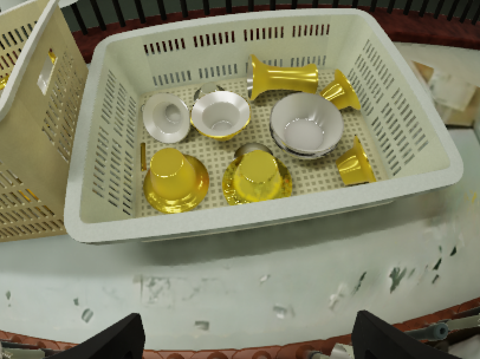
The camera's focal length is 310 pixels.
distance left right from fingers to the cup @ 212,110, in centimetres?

Left: 5.8 centimetres.

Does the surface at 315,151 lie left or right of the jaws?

Right.

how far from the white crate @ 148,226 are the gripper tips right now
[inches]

9.2 inches.

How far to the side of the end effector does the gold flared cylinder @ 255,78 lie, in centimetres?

Right: 1.3 centimetres.

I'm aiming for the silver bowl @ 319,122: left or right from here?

Right.

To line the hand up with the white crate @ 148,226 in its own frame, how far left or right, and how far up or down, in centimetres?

Left: 10.2 centimetres, down: 6.0 centimetres.

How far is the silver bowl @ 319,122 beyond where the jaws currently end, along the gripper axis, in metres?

0.420 metres.

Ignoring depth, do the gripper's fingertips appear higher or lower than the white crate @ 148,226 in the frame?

Lower.

